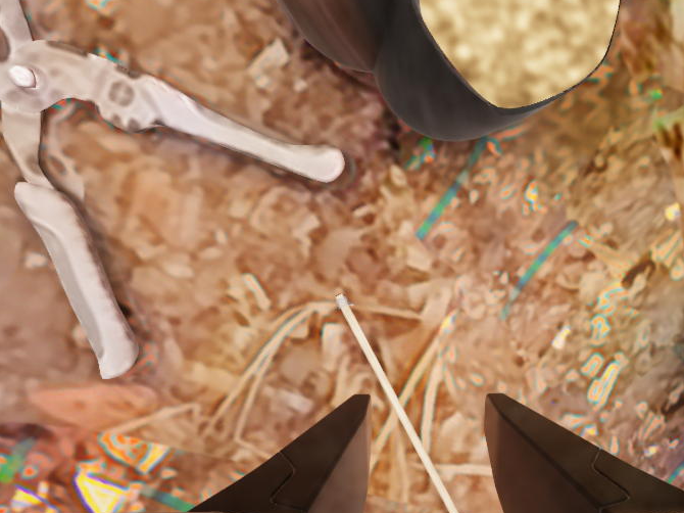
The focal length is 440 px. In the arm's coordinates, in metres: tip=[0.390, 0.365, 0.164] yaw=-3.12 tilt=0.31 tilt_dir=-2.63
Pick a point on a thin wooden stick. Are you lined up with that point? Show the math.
Thin wooden stick: pixel (345, 310)
Going straight down, the gripper lands at: (338, 314)
Offset right in the image ~ 0.004 m
Offset up in the image ~ 0.003 m
Image right, in the arm's axes = (cos(yaw), sin(yaw)) = (cos(-3.12), sin(-3.12)) = (-1.000, -0.022)
Image up, in the arm's axes = (-sin(yaw), cos(yaw)) = (0.022, -1.000)
Move = offset right * image right + offset up * image up = 0.004 * (-1.000, -0.022) + 0.003 * (0.022, -1.000) = (-0.004, -0.003) m
Target = tip + move = (0.390, 0.365) + (-0.004, -0.003) = (0.386, 0.362) m
Length of the move = sqrt((-0.004)**2 + (-0.003)**2) = 0.005 m
Lined up (within 0.02 m)? 0.005 < 0.02, so yes
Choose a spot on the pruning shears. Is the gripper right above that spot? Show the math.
Pruning shears: pixel (51, 215)
Going straight down, the gripper lands at: (338, 314)
Offset right in the image ~ -0.132 m
Offset up in the image ~ 0.056 m
Image right, in the arm's axes = (cos(yaw), sin(yaw)) = (cos(-3.12), sin(-3.12)) = (-1.000, -0.022)
Image up, in the arm's axes = (-sin(yaw), cos(yaw)) = (0.022, -1.000)
Move = offset right * image right + offset up * image up = -0.132 * (-1.000, -0.022) + 0.056 * (0.022, -1.000) = (0.133, -0.053) m
Target = tip + move = (0.390, 0.365) + (0.133, -0.053) = (0.523, 0.312) m
Length of the move = sqrt(0.133**2 + (-0.053)**2) = 0.143 m
Lined up (within 0.02 m)? 0.143 >= 0.02, so no
